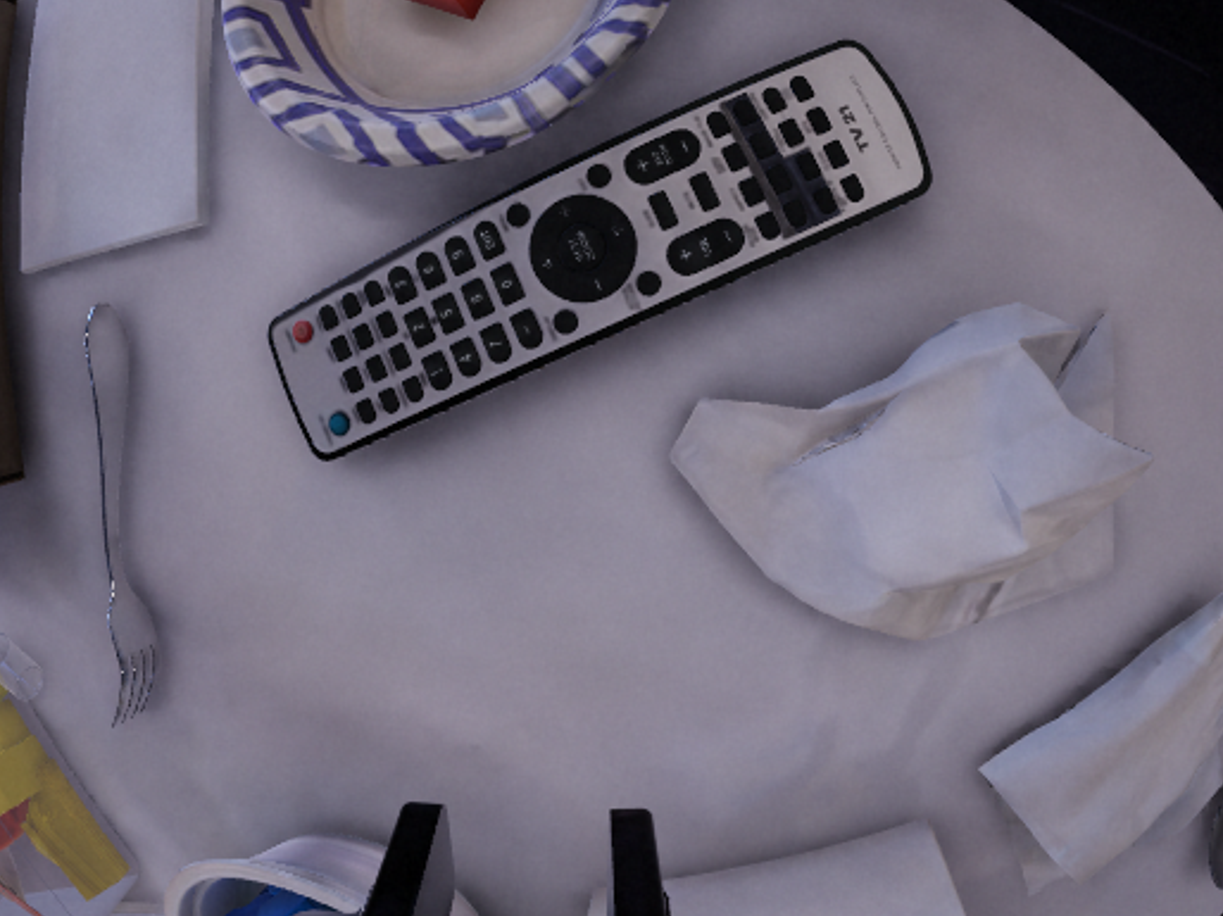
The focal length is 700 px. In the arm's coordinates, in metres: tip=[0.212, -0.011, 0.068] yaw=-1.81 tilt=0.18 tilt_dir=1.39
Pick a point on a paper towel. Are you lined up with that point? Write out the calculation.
Paper towel: pixel (1129, 795)
Going straight down, the gripper lands at: (612, 598)
Error right in the picture ≈ 0.197 m
Error up in the picture ≈ -0.081 m
Picture right, in the arm's axes = (cos(yaw), sin(yaw)) = (cos(-1.81), sin(-1.81)) = (-0.237, -0.972)
Picture up, in the arm's axes = (-sin(yaw), cos(yaw)) = (0.972, -0.237)
Move = error right * picture right + error up * picture up = 0.197 * (-0.237, -0.972) + (-0.081) * (0.972, -0.237) = (-0.125, -0.172) m
Goal = tip + move = (0.212, -0.011) + (-0.125, -0.172) = (0.087, -0.183) m
Distance to move = sqrt((-0.125)^2 + (-0.172)^2) = 0.213 m
Lined up (within 0.02 m)? 0.213 >= 0.02, so no
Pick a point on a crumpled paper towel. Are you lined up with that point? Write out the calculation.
Crumpled paper towel: pixel (967, 507)
Going straight down, the gripper lands at: (612, 598)
Error right in the picture ≈ 0.097 m
Error up in the picture ≈ 0.040 m
Picture right, in the arm's axes = (cos(yaw), sin(yaw)) = (cos(-1.81), sin(-1.81)) = (-0.237, -0.972)
Picture up, in the arm's axes = (-sin(yaw), cos(yaw)) = (0.972, -0.237)
Move = error right * picture right + error up * picture up = 0.097 * (-0.237, -0.972) + 0.040 * (0.972, -0.237) = (0.016, -0.104) m
Goal = tip + move = (0.212, -0.011) + (0.016, -0.104) = (0.228, -0.115) m
Distance to move = sqrt(0.016^2 + (-0.104)^2) = 0.105 m
Lined up (within 0.02 m)? 0.105 >= 0.02, so no
